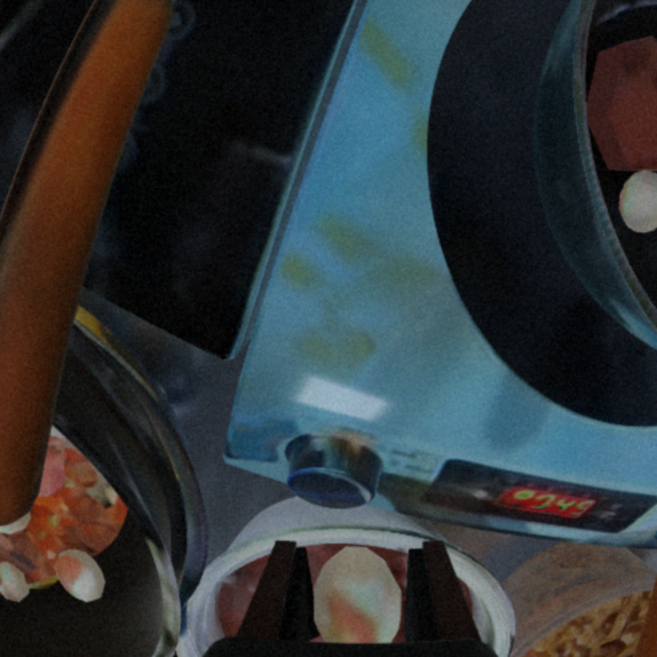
From this vantage point, how far off is the spot at 18,496? about 105 millimeters
How far does the spot at 250,261 sit from the spot at 52,501? about 148 millimeters
What's the range from the camera to the spot at 544,500? about 235 millimeters
Compute the depth of the small egg seen at 365,580 in camera coordinates. about 101 millimeters
How much distance separates the camera from the spot at 508,492? about 233 millimeters
nearer the camera? the spot at 250,261 or the spot at 103,79 the spot at 103,79
Estimate how far from the lens the spot at 52,501 is. about 211 millimeters
Tell me the distance between the camera and the spot at 204,76. about 193 millimeters
